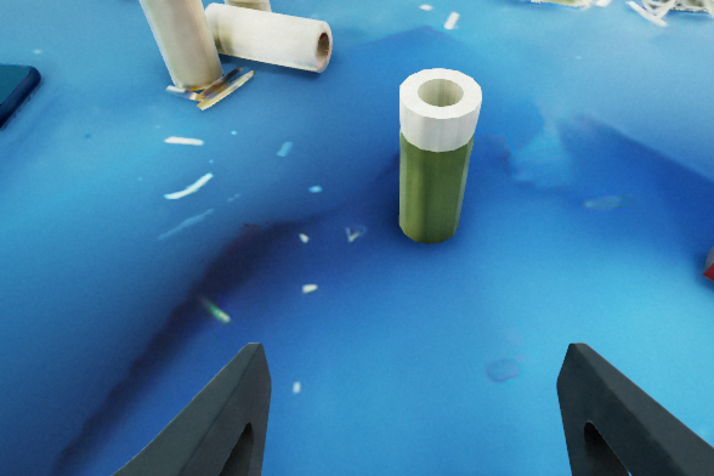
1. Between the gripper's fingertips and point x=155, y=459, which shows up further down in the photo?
point x=155, y=459
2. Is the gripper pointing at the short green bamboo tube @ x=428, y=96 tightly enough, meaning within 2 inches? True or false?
true
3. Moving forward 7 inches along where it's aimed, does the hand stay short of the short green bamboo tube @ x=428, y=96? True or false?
false
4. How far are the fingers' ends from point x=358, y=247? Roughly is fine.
4 inches
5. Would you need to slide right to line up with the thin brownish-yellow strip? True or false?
false
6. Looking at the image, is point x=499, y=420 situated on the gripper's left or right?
right
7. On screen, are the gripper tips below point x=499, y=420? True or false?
false
